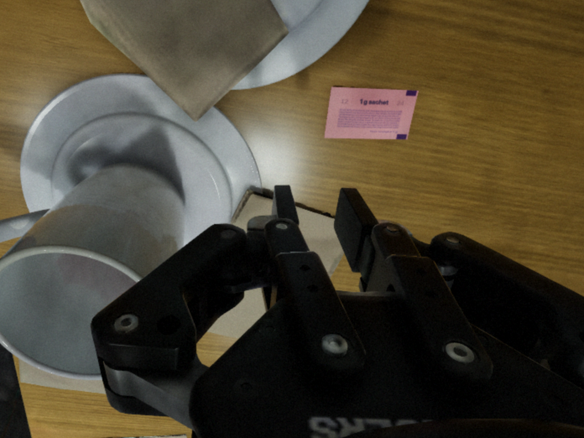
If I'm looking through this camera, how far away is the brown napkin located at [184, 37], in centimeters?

Roughly 21.9 cm from the viewpoint.

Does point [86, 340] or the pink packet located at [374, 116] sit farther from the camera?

I think the pink packet located at [374, 116].

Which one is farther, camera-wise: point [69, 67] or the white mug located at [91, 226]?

It would be point [69, 67].

